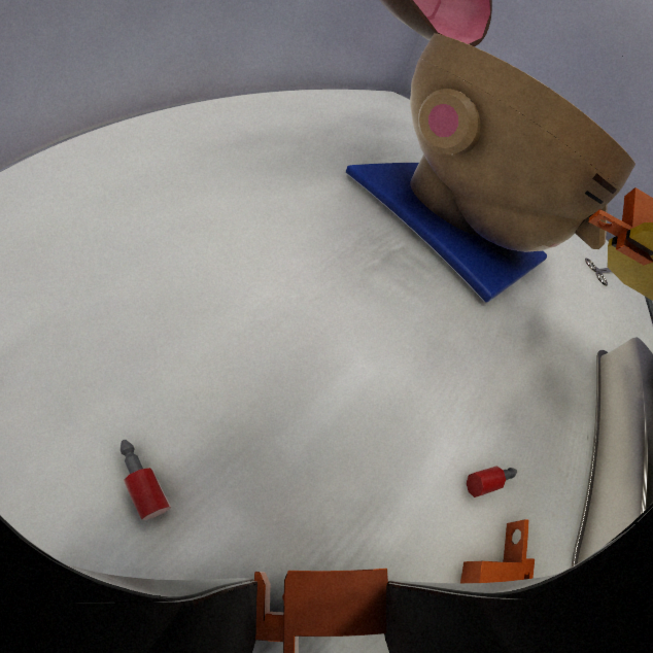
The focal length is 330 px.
farther from lens, the spot at [128, 111] or the spot at [586, 492]: spot at [128, 111]
depth at the spot at [442, 416] (meters): 0.161
viewer distance to the spot at [107, 325] (meters): 0.140
Euclidean distance the spot at [442, 416] to the spot at [107, 325] (meters): 0.175
Euclidean the spot at [586, 492]–the spot at [512, 269] (meters): 0.184
depth separation the spot at [512, 269] to the spot at [649, 344] (meters): 0.069
